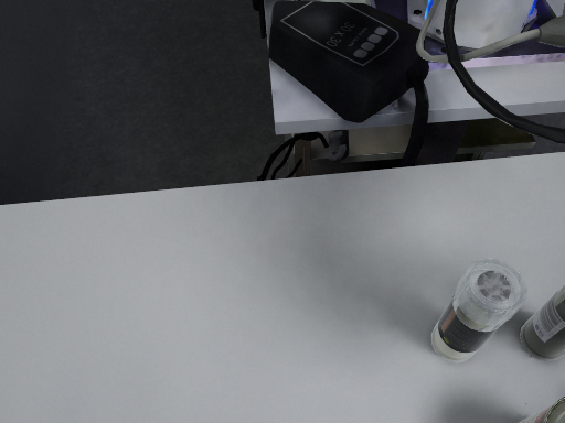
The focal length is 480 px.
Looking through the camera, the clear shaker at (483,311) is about 358 millimeters away.
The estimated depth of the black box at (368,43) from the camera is 602 millimeters.
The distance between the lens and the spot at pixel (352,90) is 584 millimeters.
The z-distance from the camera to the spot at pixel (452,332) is 416 millimeters.
